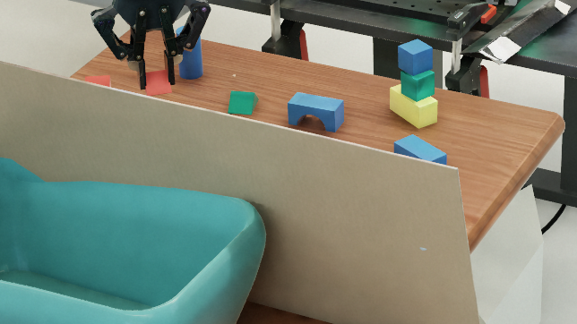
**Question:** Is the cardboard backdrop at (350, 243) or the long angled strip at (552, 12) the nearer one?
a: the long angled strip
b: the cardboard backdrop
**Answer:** b

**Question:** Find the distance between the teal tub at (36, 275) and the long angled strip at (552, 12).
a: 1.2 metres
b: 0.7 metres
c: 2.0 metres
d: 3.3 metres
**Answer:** b

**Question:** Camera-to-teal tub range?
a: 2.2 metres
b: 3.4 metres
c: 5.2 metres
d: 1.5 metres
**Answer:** a

